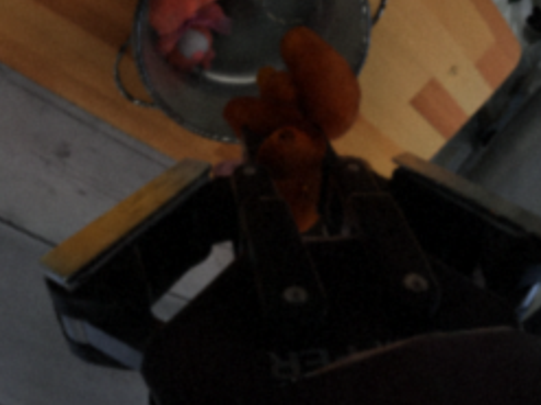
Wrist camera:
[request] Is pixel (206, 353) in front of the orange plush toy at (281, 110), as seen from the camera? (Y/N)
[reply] Y
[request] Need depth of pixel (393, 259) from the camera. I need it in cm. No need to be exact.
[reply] 9 cm
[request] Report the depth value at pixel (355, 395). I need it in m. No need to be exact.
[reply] 0.04 m
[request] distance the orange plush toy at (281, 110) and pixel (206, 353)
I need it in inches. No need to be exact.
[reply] 4 in
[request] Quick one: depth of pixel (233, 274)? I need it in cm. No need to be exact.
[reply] 9 cm
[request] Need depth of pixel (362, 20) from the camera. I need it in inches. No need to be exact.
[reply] 8 in
